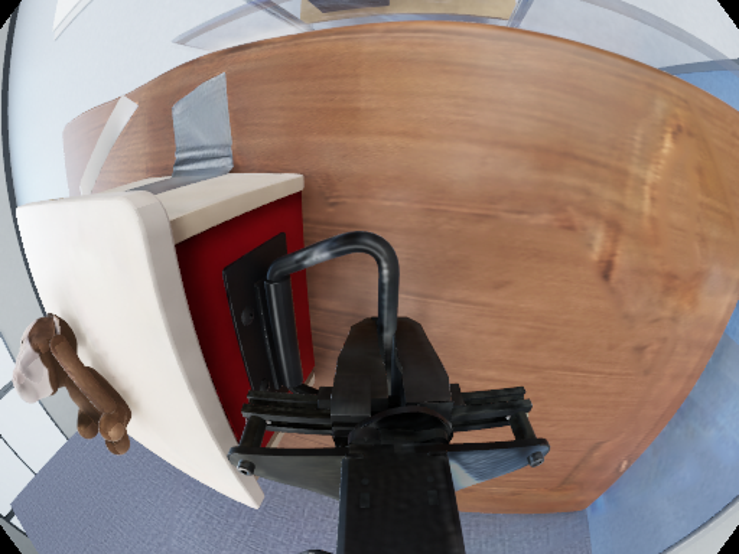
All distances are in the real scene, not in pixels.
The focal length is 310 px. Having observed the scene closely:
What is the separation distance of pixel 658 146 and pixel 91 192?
1.369ft

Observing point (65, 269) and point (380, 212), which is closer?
point (65, 269)

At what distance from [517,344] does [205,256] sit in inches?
6.18

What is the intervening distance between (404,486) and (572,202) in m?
0.133

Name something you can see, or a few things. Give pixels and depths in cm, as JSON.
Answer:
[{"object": "brown monkey", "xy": [35, 362], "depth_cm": 6.6}, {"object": "cream drawer box", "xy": [127, 254], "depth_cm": 5.8}]

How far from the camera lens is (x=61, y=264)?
0.075m

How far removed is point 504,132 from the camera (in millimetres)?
114

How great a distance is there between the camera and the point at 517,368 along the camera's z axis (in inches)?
6.35

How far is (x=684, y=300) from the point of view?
11.4 centimetres

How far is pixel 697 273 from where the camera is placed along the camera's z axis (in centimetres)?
10.5

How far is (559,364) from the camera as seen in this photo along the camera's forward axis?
0.153 m

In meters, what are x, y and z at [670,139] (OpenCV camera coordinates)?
(0.148, -0.068, 0.087)

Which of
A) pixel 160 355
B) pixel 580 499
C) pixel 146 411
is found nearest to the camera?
pixel 160 355

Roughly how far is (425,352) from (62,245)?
0.457 feet

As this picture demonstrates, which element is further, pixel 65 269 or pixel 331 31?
pixel 331 31

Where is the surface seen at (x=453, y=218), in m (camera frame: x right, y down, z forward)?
(0.039, -0.027, 0.137)

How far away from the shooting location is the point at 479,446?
0.073 metres

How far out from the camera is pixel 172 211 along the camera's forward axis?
7.6cm
